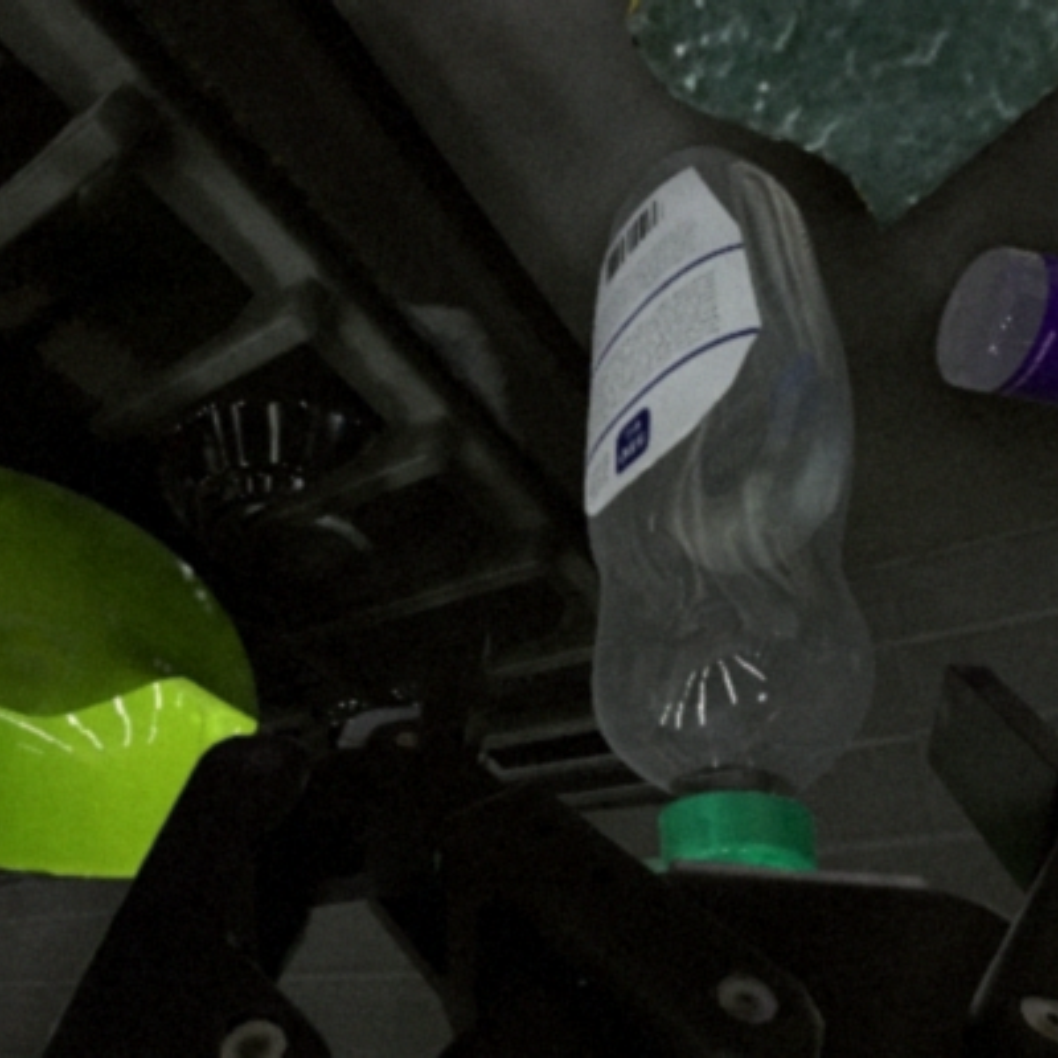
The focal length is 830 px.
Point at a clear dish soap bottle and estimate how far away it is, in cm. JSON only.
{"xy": [731, 474], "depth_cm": 18.3}
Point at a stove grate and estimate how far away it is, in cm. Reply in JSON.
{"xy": [218, 189], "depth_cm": 19.8}
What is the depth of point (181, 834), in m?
0.093
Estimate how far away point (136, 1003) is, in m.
0.071
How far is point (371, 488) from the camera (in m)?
0.255
